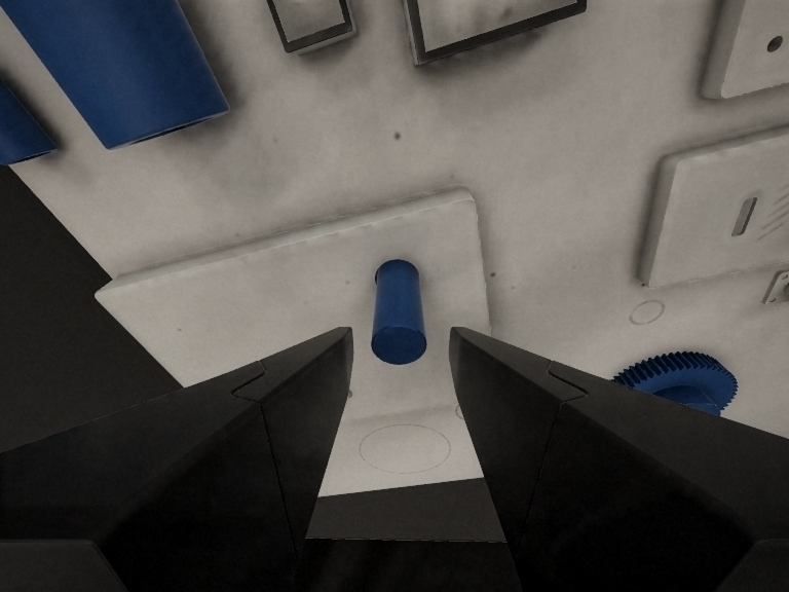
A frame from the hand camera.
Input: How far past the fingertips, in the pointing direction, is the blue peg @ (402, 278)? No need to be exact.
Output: That'd be 2 centimetres.
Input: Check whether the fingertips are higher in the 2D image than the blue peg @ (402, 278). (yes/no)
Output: No.
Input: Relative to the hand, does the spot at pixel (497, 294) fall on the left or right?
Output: It's right for the spot at pixel (497, 294).
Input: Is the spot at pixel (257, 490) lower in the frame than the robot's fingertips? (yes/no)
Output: Yes.
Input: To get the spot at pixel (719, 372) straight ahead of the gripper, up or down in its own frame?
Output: The gripper should go down.
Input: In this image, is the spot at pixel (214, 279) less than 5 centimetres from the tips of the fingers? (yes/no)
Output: No
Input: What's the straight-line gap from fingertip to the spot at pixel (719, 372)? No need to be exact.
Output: Approximately 17 centimetres.
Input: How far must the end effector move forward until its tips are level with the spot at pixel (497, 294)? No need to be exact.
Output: Roughly 5 centimetres.
